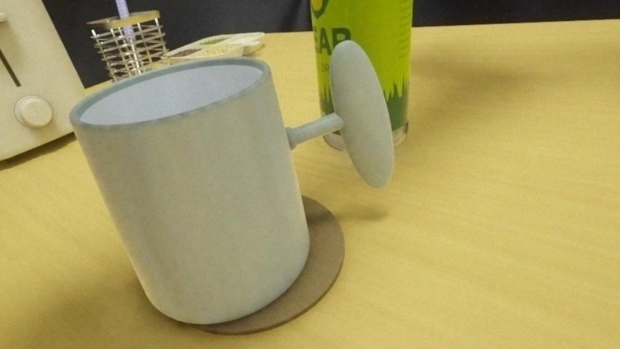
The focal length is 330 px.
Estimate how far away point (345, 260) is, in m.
0.168
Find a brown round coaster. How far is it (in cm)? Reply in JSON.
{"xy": [278, 312], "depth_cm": 14.5}
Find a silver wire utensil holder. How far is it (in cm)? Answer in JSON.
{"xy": [152, 14], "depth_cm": 46.8}
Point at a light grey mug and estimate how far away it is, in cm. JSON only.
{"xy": [191, 232], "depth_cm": 12.0}
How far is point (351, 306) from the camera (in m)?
0.146
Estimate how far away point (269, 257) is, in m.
0.138
